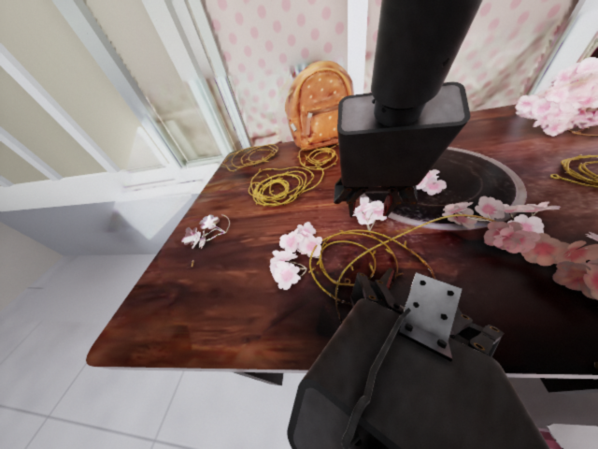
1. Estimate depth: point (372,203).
35.5 cm
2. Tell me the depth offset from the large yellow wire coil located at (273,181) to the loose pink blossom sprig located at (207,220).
-9.3 cm
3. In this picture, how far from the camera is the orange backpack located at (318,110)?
53.9 cm
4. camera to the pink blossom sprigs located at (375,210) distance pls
34.4 cm
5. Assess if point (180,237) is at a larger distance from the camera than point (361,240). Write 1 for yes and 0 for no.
1
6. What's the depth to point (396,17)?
9.2 cm
